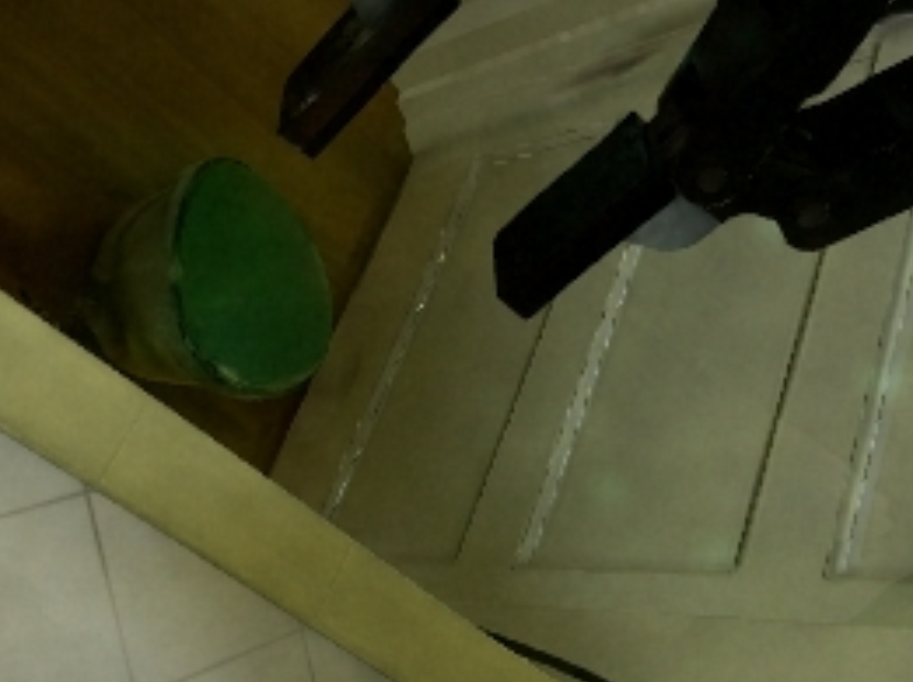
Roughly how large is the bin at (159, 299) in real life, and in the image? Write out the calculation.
True span: about 30.4 cm
Edge pixels: (87, 278), (324, 278)
Apparent span = 324 - 87 = 237 px
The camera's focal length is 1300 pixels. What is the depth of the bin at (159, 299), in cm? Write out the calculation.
Distance from the camera = focal length * true span / apparent span = 1300 * 30.4 / 237 = 166.8 cm
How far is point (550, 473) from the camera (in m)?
1.424
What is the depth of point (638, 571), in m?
1.258
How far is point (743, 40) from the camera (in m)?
0.210
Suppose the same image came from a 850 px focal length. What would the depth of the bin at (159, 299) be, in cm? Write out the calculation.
Distance from the camera = focal length * true span / apparent span = 850 * 30.4 / 237 = 109.0 cm
